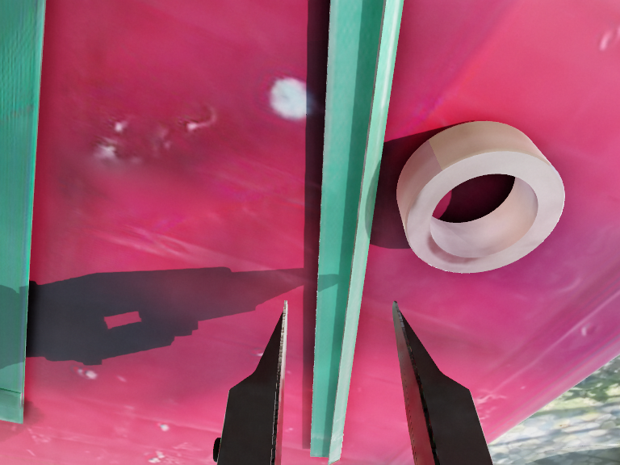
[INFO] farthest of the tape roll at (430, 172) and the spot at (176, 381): spot at (176, 381)
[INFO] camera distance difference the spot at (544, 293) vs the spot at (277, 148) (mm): 37
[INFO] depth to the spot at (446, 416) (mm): 95
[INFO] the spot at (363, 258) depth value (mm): 142
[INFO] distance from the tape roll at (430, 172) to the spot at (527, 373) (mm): 132
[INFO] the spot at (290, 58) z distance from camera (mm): 107
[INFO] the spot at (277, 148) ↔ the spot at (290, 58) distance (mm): 25
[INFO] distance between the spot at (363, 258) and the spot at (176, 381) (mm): 114
